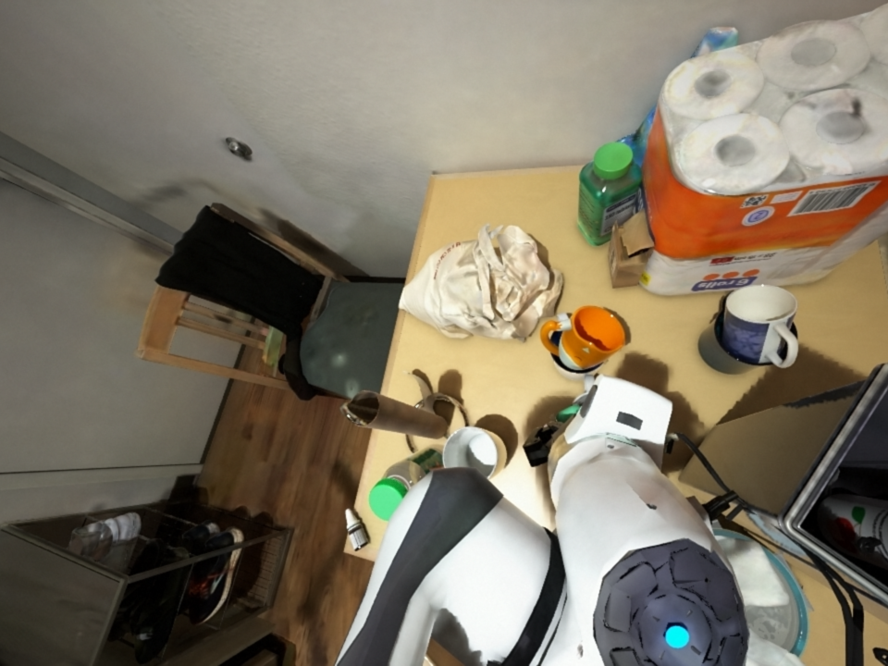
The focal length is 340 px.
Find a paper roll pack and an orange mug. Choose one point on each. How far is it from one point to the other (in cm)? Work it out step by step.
Paper roll pack: at (858, 104), depth ≈ 37.4 cm
Orange mug: at (588, 335), depth ≈ 58.8 cm
Gap in the image plane ≈ 33.6 cm
Depth gap = 58.8 - 37.4 = 21.4 cm
Total distance = √(gap in the image plane² + depth gap²) = √(33.6² + 21.4²) = 39.8 cm
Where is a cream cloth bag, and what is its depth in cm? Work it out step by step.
Location: (467, 305)
Edges: (440, 332), (536, 245)
Apparent size = √((536 - 440)² + (332 - 245)²) = 130 px
Real size ≈ 25.5 cm
Depth = focal length · real size / apparent size = 340 · 25.5 / 130 = 66.7 cm
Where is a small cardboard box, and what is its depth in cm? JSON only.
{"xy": [635, 238], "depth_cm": 56.8}
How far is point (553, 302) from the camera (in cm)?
66.7
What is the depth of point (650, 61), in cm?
57.9
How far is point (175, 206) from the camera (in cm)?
134.8
